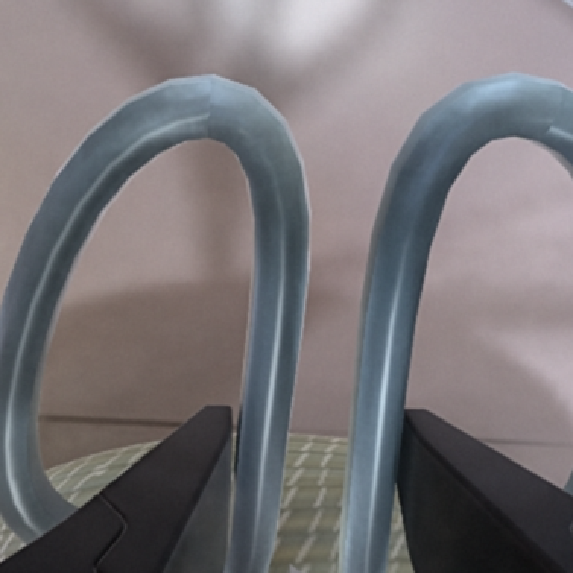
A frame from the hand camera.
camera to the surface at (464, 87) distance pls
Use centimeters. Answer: 8.7
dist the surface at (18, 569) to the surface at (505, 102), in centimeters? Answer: 7.2
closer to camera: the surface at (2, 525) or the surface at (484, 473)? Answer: surface at (484, 473)
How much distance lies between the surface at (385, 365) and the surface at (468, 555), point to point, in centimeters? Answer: 2.7
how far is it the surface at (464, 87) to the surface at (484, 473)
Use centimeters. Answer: 4.6
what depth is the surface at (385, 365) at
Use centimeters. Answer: 9.7
